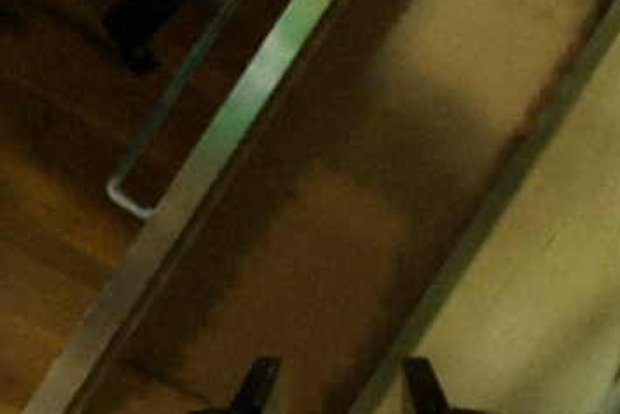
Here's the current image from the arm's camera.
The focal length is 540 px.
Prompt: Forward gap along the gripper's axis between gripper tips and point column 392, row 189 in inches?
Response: about 13.6 inches

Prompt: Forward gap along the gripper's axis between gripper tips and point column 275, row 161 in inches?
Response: about 12.7 inches

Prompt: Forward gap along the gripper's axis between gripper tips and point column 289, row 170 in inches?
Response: about 12.8 inches

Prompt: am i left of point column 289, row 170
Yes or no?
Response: no

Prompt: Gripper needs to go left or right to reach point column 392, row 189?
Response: right

